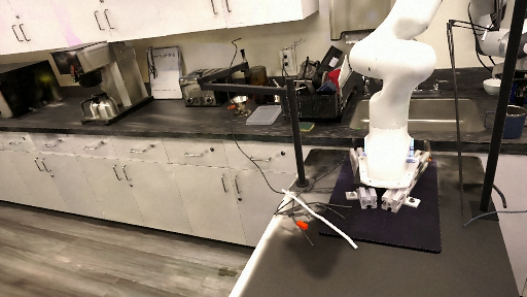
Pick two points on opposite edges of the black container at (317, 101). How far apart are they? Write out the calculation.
Actual span: about 12.4 cm
Endpoints: (317, 90), (317, 117)
Span in the image = 117 - 90 = 27 px
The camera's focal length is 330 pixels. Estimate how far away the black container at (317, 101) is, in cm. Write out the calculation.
Distance from the camera = focal length * actual span / span in the image = 330 * 12.4 / 27 = 151.6 cm
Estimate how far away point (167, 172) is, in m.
1.96
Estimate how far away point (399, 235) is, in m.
0.86
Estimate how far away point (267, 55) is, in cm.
200.9
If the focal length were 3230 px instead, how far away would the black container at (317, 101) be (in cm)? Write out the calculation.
Distance from the camera = focal length * actual span / span in the image = 3230 * 12.4 / 27 = 1483.4 cm
